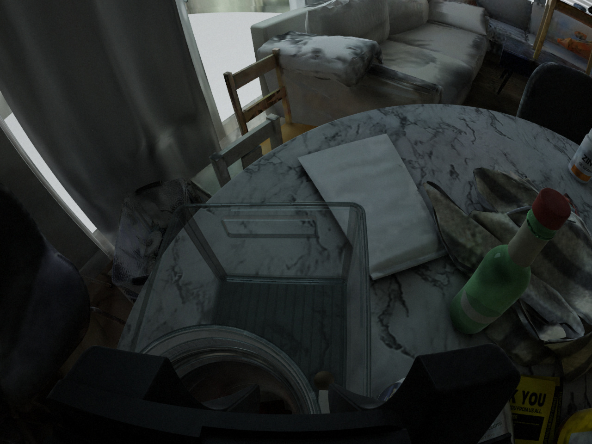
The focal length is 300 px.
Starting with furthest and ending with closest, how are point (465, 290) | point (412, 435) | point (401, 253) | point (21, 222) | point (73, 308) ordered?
point (21, 222), point (73, 308), point (401, 253), point (465, 290), point (412, 435)

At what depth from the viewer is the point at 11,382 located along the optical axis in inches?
18.72

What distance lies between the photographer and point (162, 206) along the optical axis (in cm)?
119.9

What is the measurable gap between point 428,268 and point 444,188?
0.436 feet

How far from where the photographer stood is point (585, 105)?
0.642 metres

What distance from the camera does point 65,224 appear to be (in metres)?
0.986

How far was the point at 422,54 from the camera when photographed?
1.510 metres

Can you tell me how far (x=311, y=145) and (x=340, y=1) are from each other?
1.332m

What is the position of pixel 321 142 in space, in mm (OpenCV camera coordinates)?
(41, -127, 460)

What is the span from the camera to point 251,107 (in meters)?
1.127

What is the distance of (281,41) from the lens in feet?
3.663

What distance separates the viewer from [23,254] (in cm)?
71.1

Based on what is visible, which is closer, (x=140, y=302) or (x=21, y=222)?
(x=140, y=302)

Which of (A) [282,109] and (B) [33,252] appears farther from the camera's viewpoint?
(A) [282,109]

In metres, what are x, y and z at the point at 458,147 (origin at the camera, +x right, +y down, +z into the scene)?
(0.268, -0.124, 0.433)

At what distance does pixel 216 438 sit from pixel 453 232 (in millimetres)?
327

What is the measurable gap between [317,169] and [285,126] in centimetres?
103.6
